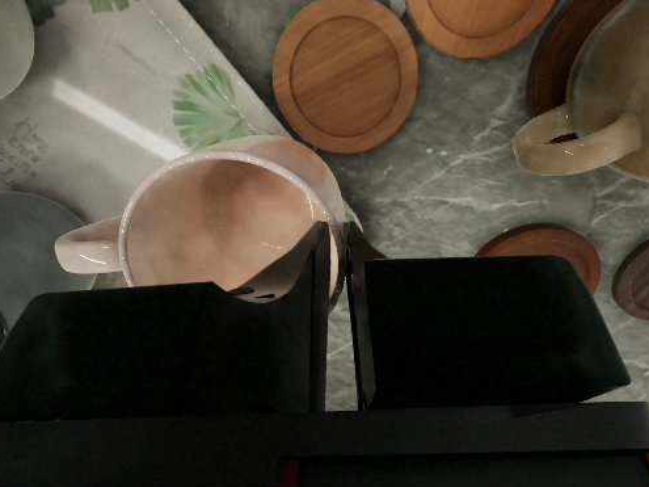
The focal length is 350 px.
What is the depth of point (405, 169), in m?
0.25
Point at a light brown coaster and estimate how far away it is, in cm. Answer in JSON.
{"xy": [362, 61], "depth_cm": 21.5}
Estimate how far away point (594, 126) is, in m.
0.18
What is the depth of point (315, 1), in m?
0.20
